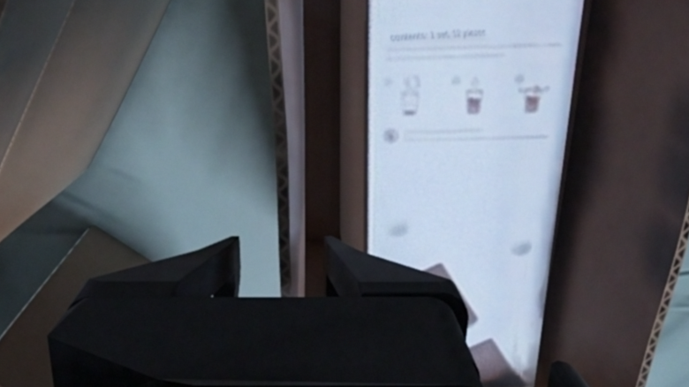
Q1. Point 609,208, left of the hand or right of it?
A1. right

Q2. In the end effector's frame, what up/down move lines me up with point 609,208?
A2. 13 mm up

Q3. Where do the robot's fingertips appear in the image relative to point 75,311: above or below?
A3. above

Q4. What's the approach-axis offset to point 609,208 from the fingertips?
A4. 8 mm

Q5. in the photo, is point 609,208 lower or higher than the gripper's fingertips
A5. higher

